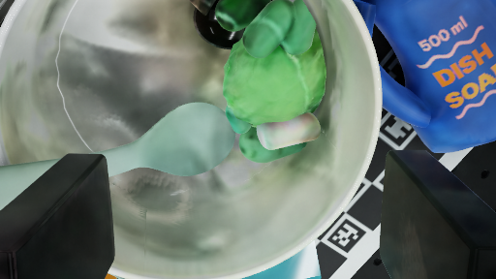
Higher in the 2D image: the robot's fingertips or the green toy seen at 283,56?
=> In the 2D image, the green toy seen at 283,56 appears higher than the robot's fingertips.
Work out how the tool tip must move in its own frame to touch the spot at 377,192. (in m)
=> The gripper should go 0.066 m right, 0.057 m down and 0.141 m forward.
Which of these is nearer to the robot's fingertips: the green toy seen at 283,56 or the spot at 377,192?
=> The green toy seen at 283,56 — that one's closer.
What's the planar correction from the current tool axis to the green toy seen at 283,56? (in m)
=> Shift 0.013 m right and 0.017 m up.
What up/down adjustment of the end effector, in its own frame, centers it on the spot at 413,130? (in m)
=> The up/down offset of the spot at 413,130 from the tool axis, in the gripper's own frame, is 0.024 m down.
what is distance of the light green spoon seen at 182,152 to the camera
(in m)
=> Approximately 0.211 m.
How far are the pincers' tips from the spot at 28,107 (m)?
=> That's about 0.119 m.
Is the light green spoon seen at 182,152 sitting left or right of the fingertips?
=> Hmm, left.
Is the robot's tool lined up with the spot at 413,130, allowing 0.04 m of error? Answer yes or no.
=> no
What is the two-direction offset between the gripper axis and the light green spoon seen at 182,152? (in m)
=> You'd move 0.028 m left and 0.027 m down.
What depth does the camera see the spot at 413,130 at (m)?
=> Depth: 0.236 m.
